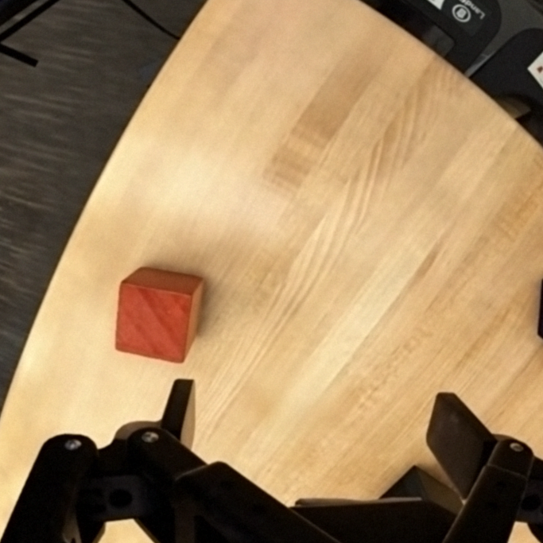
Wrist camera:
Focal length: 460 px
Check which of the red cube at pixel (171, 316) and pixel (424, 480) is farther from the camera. Pixel (424, 480).
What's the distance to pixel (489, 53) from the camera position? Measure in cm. 119.2cm.
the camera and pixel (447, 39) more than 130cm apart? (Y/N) N.
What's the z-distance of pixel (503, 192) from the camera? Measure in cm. 31.8cm.
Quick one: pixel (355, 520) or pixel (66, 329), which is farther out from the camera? Pixel (66, 329).
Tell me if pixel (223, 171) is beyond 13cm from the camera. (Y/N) Y.
